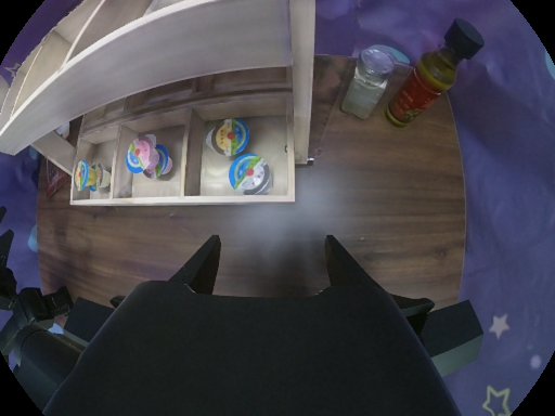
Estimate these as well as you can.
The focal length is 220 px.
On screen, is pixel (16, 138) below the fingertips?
no
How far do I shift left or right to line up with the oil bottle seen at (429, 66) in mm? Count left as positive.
-154
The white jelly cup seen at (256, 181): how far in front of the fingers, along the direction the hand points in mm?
117
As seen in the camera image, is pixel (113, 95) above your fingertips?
yes
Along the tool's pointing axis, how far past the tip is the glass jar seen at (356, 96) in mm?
167
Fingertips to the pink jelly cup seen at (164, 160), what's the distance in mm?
210
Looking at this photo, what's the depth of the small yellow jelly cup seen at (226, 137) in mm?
252
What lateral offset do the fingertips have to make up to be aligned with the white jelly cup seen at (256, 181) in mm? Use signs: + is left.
21
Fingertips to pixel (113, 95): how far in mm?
151
